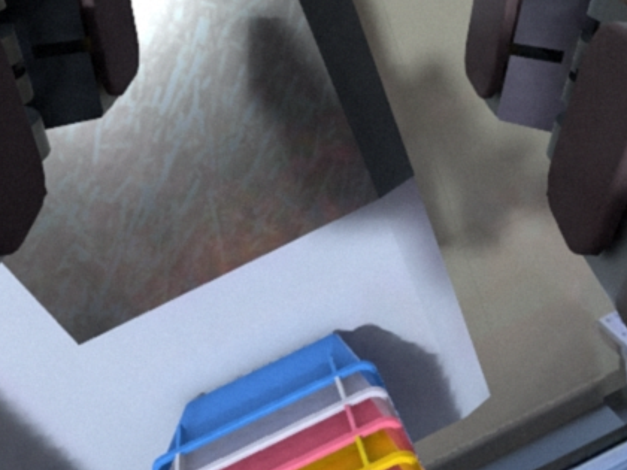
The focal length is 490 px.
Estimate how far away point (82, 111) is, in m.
0.110
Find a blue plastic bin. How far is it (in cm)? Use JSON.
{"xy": [205, 423], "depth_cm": 39.3}
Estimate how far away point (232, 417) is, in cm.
38.5
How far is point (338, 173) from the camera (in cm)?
37.6
